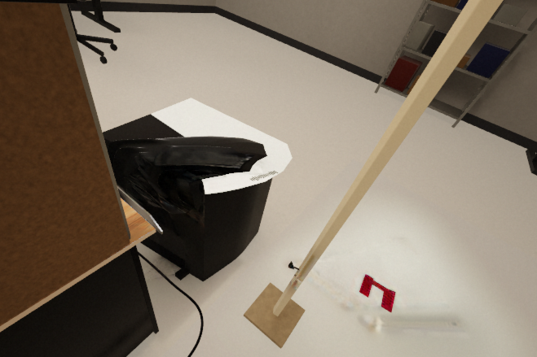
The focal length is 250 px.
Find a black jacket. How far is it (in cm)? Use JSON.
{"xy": [147, 175], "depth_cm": 69.0}
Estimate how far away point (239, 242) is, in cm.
103.1
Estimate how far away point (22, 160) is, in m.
0.253
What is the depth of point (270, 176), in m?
0.763
